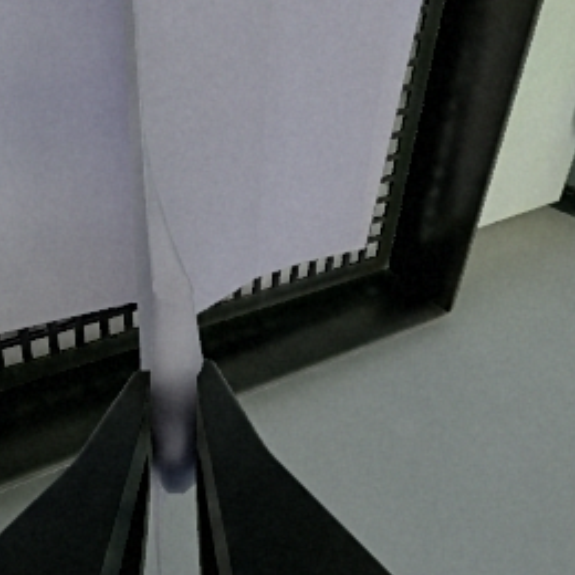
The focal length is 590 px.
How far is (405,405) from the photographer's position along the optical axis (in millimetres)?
334

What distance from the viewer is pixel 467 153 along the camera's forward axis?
13.36 inches

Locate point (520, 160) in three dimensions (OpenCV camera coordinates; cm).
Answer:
(16.2, -9.5, 45.2)

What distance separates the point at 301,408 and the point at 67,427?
4.74 inches

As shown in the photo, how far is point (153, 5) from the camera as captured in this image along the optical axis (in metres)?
0.21

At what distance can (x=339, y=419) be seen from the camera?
321mm

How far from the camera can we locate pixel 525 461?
0.31 m

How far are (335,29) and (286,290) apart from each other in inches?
6.02

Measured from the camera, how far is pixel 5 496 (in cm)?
25.9

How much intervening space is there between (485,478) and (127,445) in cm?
25.5

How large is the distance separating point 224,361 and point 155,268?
0.754 ft

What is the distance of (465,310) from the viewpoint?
0.41 m

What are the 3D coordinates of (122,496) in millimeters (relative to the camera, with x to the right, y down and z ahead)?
(-20, 24, 71)

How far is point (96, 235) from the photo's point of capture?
0.870 ft

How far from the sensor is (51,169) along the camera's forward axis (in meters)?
0.23

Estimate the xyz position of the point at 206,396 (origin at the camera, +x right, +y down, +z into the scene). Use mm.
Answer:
(-13, 16, 92)
